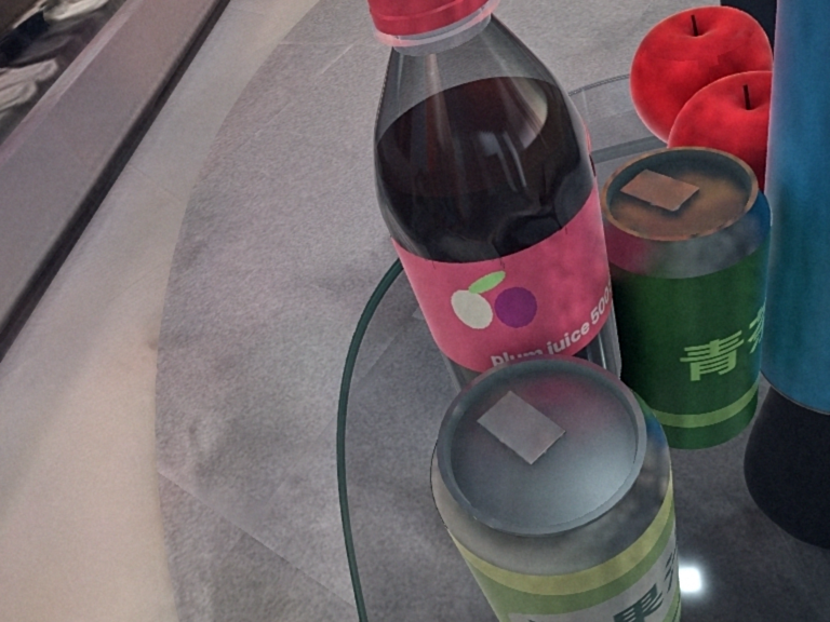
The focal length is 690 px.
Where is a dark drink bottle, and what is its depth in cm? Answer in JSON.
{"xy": [455, 121], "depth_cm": 16.9}
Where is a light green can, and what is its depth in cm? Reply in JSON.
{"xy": [553, 528], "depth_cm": 16.7}
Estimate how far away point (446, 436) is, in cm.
19.6
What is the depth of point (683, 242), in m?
0.21
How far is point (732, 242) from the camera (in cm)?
21.3
